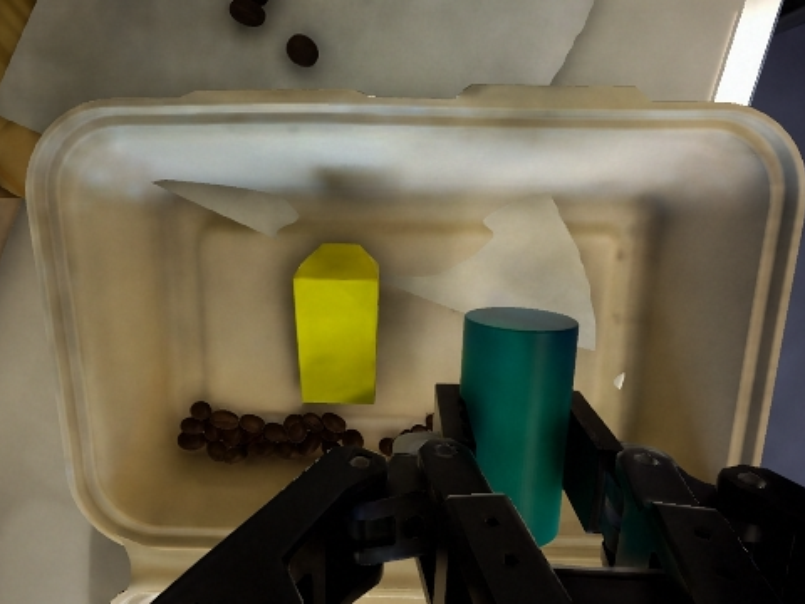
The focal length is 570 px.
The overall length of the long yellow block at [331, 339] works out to 0.063 m.
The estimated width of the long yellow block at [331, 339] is 0.029 m.
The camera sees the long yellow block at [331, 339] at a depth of 0.208 m.
